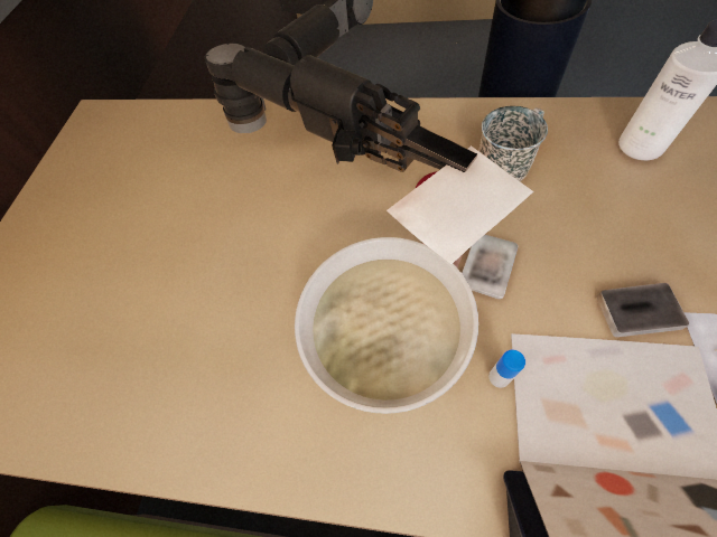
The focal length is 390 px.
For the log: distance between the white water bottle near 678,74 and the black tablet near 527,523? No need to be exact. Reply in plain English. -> The Euclidean distance from the white water bottle near 678,74 to the black tablet near 527,523 measures 57 cm.
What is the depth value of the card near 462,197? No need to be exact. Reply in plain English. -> The camera sees the card near 462,197 at a depth of 36 cm.
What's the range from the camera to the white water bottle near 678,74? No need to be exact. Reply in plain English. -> By my estimate, the white water bottle near 678,74 is 51 cm from the camera.
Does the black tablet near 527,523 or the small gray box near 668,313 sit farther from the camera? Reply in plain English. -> Between the black tablet near 527,523 and the small gray box near 668,313, the greater distance from the camera belongs to the small gray box.
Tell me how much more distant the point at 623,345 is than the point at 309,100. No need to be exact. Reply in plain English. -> Relative to the camera, the point at 623,345 is deeper than the point at 309,100 by 7 cm.
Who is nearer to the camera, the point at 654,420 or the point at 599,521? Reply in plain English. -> The nearer to the camera, of the point at 654,420 and the point at 599,521, is the point at 599,521.
